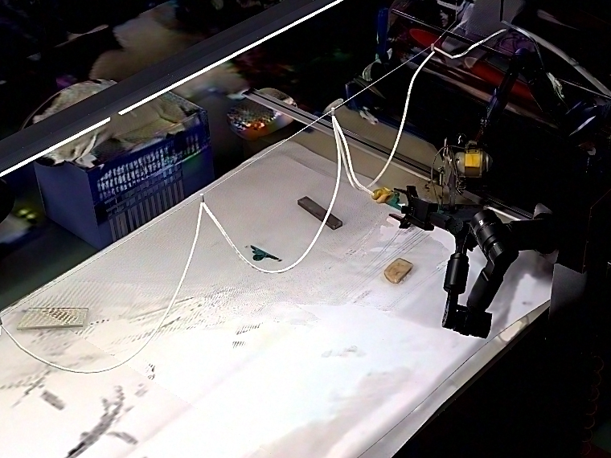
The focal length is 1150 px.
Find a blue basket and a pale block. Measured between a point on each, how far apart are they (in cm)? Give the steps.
Blue basket: at (190, 145), depth ≈ 588.2 cm
Pale block: at (63, 314), depth ≈ 412.0 cm
Offset in the image plane ≈ 78.6 cm
Depth offset = 588.2 − 412.0 = 176.2 cm
Total distance = √(offset in the image plane² + depth offset²) = √(78.6² + 176.2²) = 192.9 cm
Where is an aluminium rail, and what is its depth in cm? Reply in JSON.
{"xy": [262, 96], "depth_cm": 534.4}
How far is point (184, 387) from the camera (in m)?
3.864
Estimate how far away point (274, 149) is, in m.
5.002
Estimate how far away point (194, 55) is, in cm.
300.6
